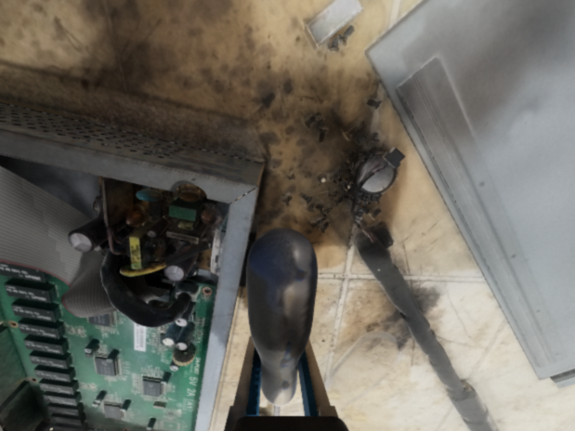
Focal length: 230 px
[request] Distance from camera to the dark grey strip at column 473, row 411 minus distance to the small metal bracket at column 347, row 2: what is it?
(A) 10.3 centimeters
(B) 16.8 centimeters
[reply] (A)
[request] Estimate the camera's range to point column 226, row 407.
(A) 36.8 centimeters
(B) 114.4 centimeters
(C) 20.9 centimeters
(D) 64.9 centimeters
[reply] (C)
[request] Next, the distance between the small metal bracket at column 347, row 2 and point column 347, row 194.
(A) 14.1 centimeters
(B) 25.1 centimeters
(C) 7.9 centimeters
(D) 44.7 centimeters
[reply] (C)
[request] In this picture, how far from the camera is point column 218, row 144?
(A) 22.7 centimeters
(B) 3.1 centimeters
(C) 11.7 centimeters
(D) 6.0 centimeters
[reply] (C)
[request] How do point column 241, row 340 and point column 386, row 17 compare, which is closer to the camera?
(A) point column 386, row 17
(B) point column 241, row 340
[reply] (A)
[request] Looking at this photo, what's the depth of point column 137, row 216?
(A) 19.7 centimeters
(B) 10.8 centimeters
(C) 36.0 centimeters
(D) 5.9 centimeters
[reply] (B)
